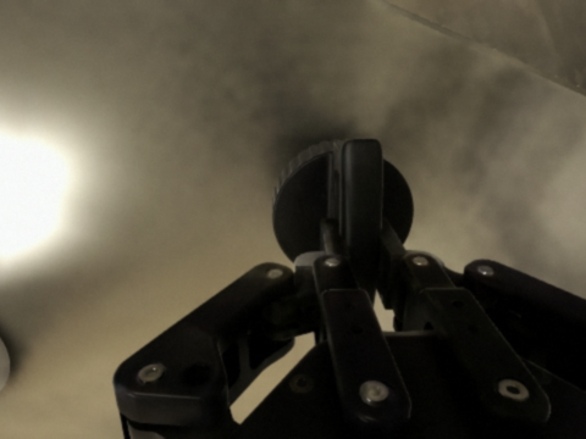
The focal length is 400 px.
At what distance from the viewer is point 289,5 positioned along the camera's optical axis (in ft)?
0.696

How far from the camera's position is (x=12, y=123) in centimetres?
23.2

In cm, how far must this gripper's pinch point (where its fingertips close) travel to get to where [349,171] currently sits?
3.9

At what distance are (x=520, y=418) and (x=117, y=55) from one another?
0.777 ft

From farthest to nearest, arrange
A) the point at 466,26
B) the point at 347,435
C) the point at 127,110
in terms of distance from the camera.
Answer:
the point at 466,26 > the point at 127,110 > the point at 347,435

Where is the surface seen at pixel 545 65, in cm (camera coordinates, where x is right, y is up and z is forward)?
(28.6, 17.5, 45.8)

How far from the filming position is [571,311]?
0.337 feet

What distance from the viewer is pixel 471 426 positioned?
0.245 feet

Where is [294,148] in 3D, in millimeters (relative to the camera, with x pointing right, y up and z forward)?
(1, 43, 241)

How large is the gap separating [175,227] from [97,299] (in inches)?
3.14

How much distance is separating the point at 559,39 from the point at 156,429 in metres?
0.546

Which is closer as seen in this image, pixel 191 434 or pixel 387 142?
pixel 191 434

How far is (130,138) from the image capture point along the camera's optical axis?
23.7cm

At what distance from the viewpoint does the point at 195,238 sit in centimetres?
26.2

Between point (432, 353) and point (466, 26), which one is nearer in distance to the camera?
point (432, 353)

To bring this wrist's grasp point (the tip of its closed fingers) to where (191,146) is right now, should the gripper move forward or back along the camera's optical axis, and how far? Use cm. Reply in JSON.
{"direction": "forward", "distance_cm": 6.6}

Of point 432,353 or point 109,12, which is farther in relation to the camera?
point 109,12

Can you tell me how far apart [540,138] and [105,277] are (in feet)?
0.948

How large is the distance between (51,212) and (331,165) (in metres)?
0.185

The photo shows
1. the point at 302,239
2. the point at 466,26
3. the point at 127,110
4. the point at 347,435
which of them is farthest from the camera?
the point at 466,26

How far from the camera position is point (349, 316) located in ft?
0.310

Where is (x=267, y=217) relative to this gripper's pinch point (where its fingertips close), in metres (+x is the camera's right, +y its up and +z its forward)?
(-0.041, 0.009, 0.083)

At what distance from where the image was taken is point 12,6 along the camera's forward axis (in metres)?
0.210

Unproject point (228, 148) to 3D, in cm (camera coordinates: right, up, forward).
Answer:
(-3.8, 4.3, 24.0)

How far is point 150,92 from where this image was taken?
22.7 centimetres

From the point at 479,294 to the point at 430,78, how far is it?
0.149m

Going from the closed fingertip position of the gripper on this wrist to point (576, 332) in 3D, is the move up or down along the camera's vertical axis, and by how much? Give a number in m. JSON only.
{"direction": "down", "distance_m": 0.020}
